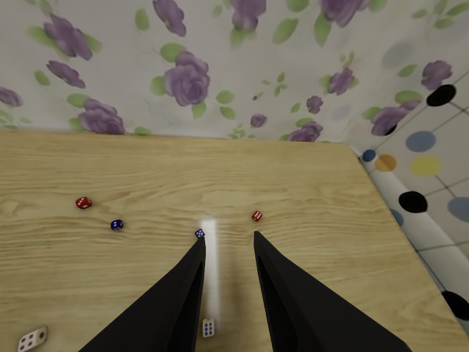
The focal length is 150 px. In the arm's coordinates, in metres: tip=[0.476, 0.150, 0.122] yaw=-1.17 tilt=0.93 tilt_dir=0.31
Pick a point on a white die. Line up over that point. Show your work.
White die: at (36, 338)
Going straight down, the gripper lands at: (218, 255)
Error right in the picture ≈ -0.194 m
Error up in the picture ≈ -0.070 m
Picture right, in the arm's axes = (cos(yaw), sin(yaw)) = (cos(-1.17), sin(-1.17)) = (0.390, -0.921)
Picture up, in the arm's axes = (-sin(yaw), cos(yaw)) = (0.921, 0.390)
Move = error right * picture right + error up * picture up = -0.194 * (0.390, -0.921) + (-0.070) * (0.921, 0.390) = (-0.140, 0.151) m
Goal = tip + move = (0.476, 0.150) + (-0.140, 0.151) = (0.336, 0.301) m
Distance to move = sqrt((-0.140)^2 + 0.151^2) = 0.206 m
Lined up before moving (within 0.02 m)? 0.206 >= 0.02, so no
